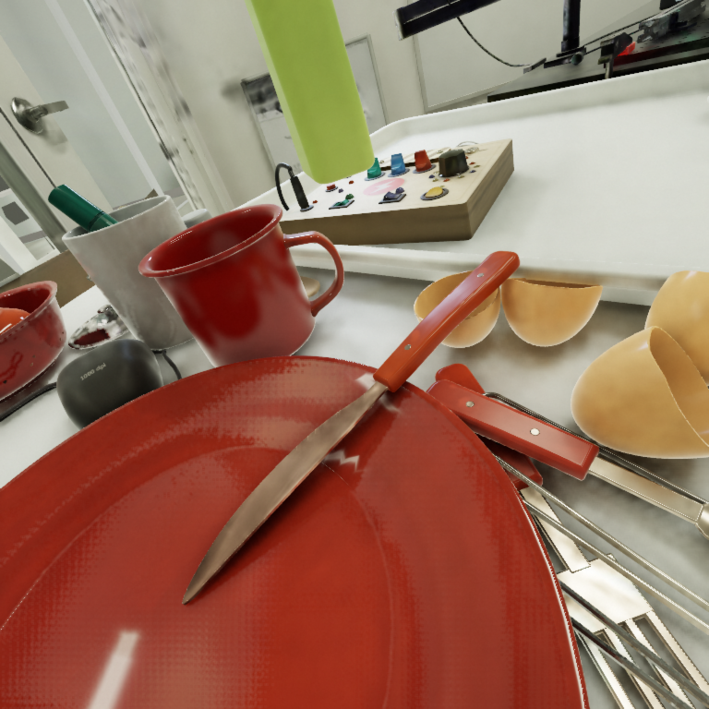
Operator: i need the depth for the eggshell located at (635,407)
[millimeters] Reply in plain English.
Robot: Maybe 124 mm.
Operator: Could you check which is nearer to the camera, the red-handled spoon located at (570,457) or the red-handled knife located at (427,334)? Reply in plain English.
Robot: The red-handled spoon.
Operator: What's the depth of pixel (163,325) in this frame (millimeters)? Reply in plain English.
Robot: 309 mm.
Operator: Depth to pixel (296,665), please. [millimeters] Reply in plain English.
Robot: 122 mm or so.
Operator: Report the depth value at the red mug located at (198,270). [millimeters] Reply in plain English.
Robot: Looks like 212 mm.
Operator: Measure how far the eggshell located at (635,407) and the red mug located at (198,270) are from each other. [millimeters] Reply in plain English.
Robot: Approximately 201 mm.
